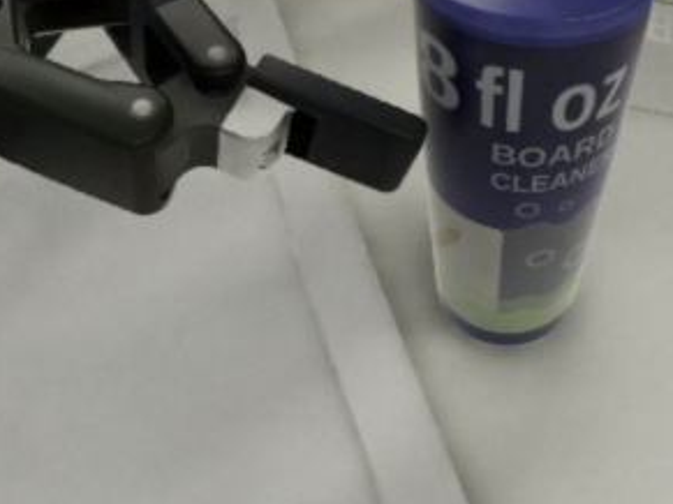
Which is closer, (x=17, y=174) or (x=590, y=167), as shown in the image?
(x=590, y=167)

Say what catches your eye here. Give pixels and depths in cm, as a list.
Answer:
- blue bottle (544,70): 9.9 cm

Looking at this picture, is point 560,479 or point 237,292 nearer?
point 560,479

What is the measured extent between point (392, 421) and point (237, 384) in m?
0.056

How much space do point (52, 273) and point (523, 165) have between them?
0.693 feet

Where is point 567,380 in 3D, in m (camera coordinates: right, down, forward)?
(0.076, 0.046, 0.194)

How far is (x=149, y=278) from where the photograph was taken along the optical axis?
9.45 inches

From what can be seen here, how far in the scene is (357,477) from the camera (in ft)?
0.608

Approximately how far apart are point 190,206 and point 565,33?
0.635 feet

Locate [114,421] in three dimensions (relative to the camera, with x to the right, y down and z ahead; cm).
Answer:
(-8.2, 6.3, 21.0)

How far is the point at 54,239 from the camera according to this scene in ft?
0.855

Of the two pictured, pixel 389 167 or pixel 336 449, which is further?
pixel 336 449

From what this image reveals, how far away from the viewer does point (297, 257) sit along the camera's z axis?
232mm

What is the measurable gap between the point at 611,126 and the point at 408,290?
0.389 feet

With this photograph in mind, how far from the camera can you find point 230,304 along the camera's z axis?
227mm

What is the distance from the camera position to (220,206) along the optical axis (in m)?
0.253

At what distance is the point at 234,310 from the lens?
0.226 meters

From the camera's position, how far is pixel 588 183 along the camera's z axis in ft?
0.429
